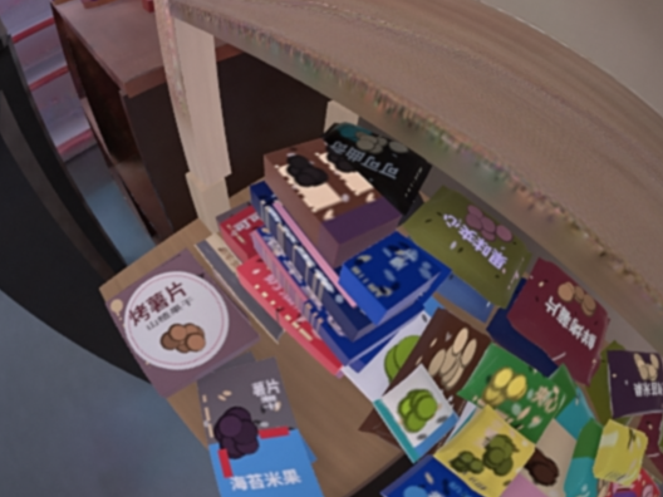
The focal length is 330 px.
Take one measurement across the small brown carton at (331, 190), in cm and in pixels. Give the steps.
Real size ≈ 5.8 cm
Edges: (295, 220), (356, 171)
Size in pixels = √((356 − 295)² + (220 − 171)²) = 78 px
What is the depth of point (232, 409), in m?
0.263
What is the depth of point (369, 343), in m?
0.211
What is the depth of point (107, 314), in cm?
47.6
